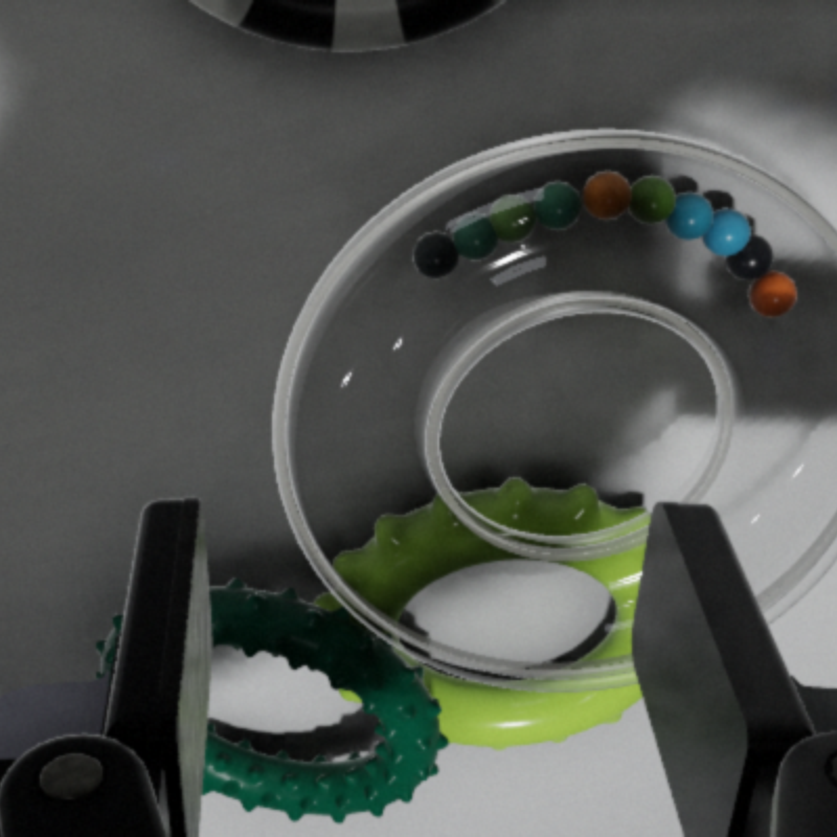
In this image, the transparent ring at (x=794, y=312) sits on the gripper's right.
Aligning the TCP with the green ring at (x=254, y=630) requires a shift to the left.
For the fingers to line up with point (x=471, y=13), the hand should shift 6 mm right.
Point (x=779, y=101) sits 79 mm from the gripper's fingertips.
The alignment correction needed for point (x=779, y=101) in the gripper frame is 48 mm right and 38 mm up.
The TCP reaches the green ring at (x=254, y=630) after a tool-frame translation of 22 mm left, 46 mm down and 46 mm forward.
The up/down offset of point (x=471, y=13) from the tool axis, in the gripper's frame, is 52 mm up.
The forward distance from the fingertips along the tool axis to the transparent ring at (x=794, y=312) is 28 mm.
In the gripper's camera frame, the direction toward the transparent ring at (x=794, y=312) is up.
